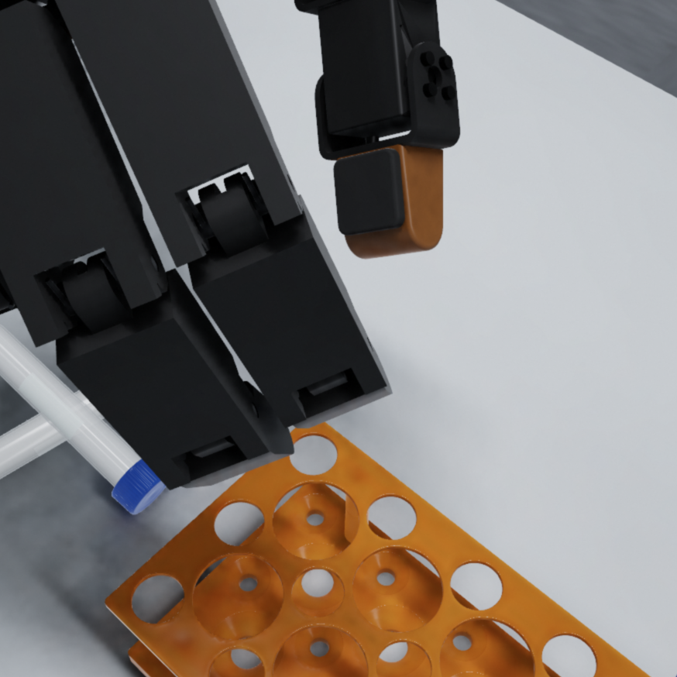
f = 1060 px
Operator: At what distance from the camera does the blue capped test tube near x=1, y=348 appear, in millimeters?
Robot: 422 mm
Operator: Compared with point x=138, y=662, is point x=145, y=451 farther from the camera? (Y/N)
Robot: N
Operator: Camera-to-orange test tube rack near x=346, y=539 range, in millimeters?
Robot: 407 mm
